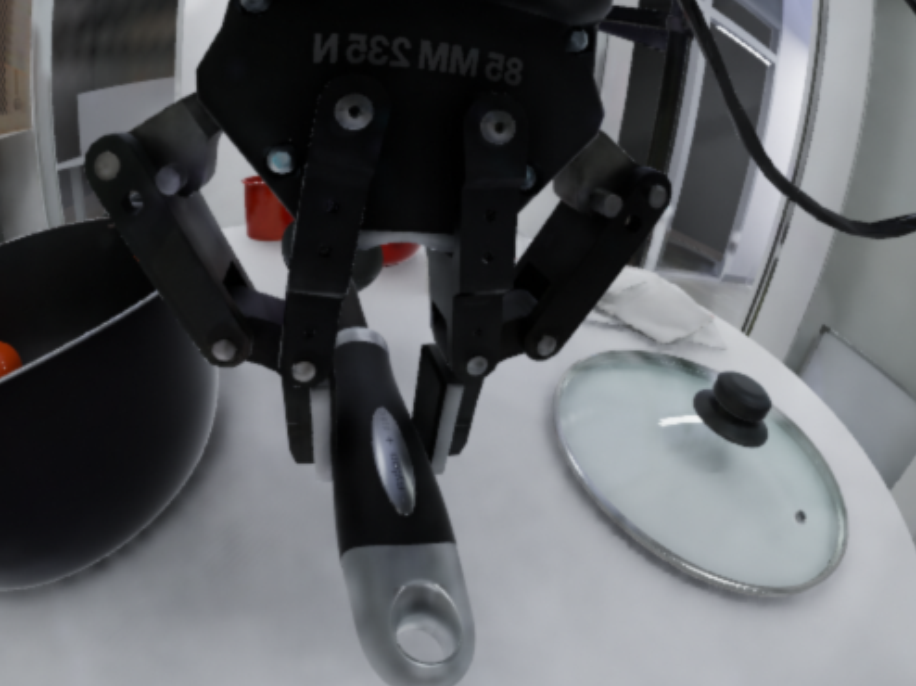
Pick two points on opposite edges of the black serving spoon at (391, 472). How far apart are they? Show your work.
Actual size ≈ 2.6 cm
Endpoints: (334, 486), (429, 464)
Apparent size = √((429 − 334)² + (486 − 464)²) = 98 px
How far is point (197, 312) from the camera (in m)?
0.088
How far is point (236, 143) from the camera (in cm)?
7.1
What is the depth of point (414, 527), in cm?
10.1
